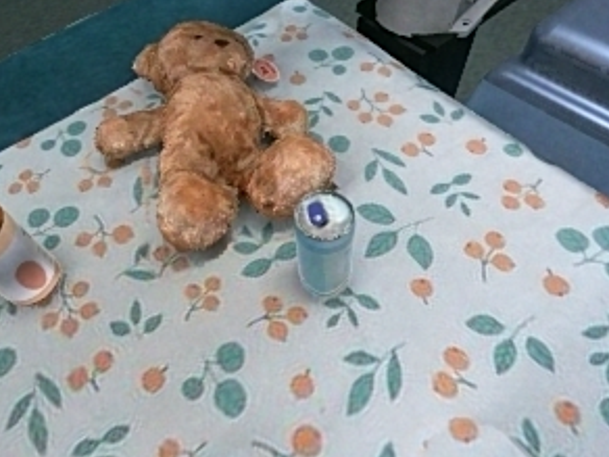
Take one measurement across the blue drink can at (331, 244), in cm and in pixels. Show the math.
Real size: about 5.3 cm
Opposite edges: (296, 244), (354, 244)
Size in pixels = 354 - 296 = 58 px
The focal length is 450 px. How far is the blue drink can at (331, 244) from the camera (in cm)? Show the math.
Depth = focal length * real size / size in pixels = 450 * 5.3 / 58 = 41.1 cm
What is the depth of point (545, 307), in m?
0.456
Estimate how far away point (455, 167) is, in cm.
56.3
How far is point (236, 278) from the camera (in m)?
0.515
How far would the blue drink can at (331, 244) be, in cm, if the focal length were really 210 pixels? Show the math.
Depth = focal length * real size / size in pixels = 210 * 5.3 / 58 = 19.2 cm
